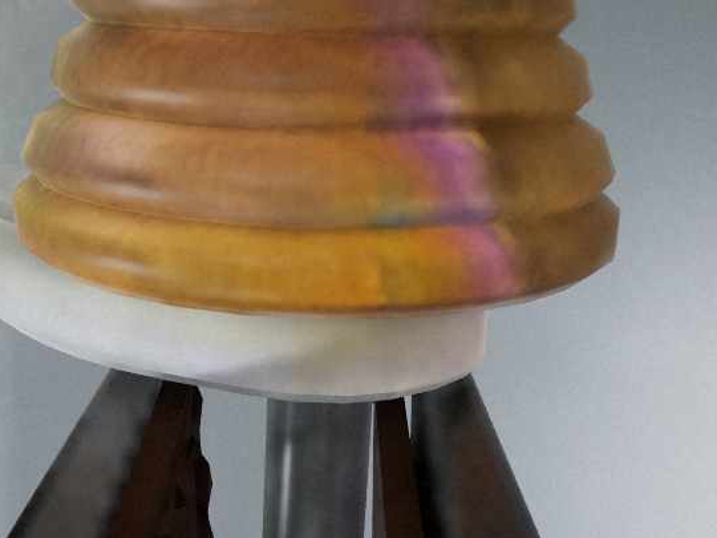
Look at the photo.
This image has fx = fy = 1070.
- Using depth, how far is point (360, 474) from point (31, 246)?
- Approx. 29 mm.
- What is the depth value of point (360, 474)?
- Approx. 76 mm.
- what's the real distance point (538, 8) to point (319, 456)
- Approx. 33 mm.
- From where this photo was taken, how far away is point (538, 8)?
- Approx. 60 mm.
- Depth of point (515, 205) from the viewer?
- Approx. 57 mm.
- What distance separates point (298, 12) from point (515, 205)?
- Approx. 15 mm.
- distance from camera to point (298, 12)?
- Approx. 55 mm.
